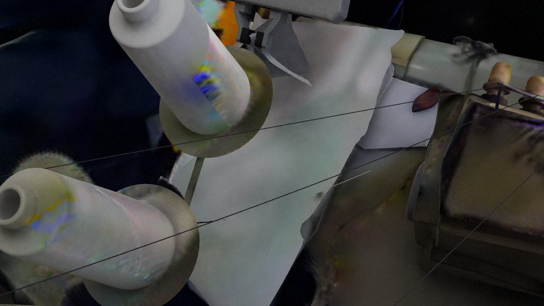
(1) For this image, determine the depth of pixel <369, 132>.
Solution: 827 millimeters
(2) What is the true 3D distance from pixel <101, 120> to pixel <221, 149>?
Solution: 297 millimeters
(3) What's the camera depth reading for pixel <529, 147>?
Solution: 527 millimeters
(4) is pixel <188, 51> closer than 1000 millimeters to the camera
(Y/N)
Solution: Y
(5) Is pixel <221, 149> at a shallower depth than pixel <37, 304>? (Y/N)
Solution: Y
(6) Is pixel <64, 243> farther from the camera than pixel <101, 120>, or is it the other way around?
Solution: Pixel <101, 120>
